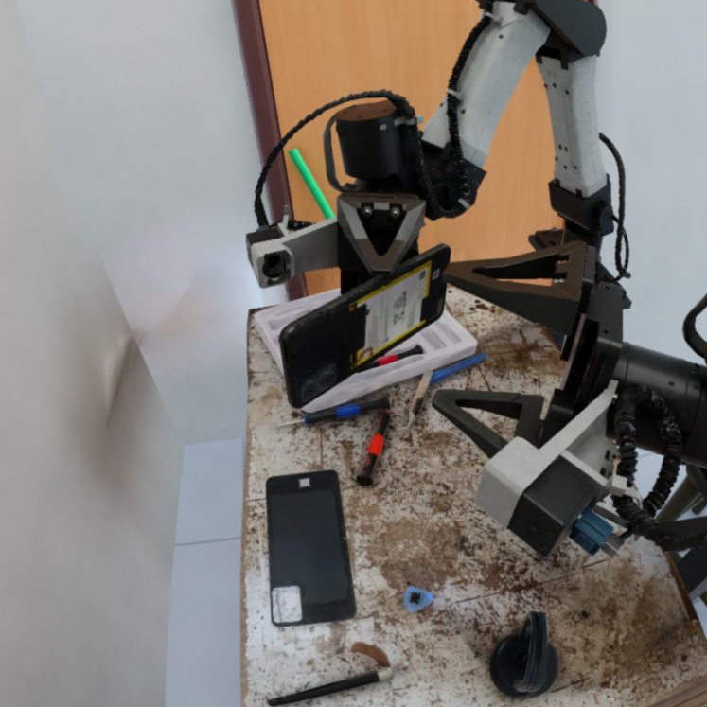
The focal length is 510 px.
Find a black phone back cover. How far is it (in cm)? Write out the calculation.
Position in the image: (308, 529)
Opposite edges: (267, 553), (348, 543)
Size in pixels = √((348 − 267)² + (553 − 543)²) = 82 px
True size ≈ 7.2 cm
Depth = focal length × true size / size in pixels = 510 × 7.2 / 82 = 44.8 cm
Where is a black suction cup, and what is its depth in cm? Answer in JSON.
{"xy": [521, 652], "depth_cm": 32.9}
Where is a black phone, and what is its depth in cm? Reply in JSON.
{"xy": [418, 290], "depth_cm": 36.6}
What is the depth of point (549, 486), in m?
0.200
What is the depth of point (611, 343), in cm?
21.4
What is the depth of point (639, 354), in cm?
23.9
